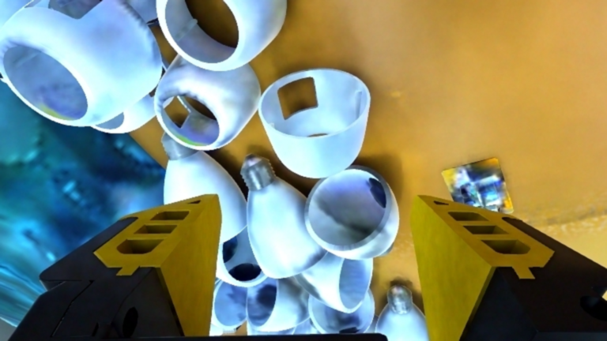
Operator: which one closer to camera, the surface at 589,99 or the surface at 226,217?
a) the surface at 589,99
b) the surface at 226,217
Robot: a
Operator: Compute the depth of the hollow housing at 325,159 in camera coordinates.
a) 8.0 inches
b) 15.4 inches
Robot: a
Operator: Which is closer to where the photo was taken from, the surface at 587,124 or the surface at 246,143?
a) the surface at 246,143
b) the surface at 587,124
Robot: b
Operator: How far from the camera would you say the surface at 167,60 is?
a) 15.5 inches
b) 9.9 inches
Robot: b
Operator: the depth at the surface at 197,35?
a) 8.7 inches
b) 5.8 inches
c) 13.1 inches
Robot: a
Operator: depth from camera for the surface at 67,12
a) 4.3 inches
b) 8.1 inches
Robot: b
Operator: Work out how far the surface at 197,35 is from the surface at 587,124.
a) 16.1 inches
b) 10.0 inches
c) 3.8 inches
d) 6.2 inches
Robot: b
